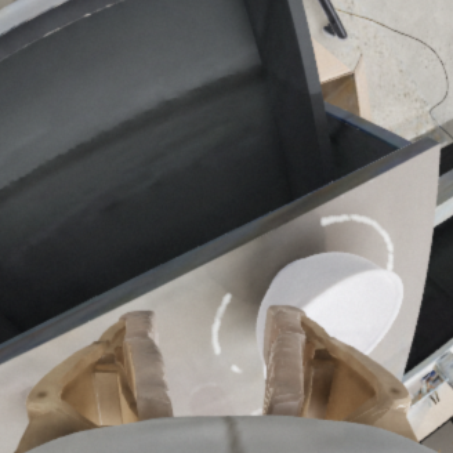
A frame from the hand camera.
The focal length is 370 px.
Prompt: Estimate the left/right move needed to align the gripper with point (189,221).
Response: left 2.2 cm

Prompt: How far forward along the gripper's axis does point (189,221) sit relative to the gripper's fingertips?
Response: 36.8 cm

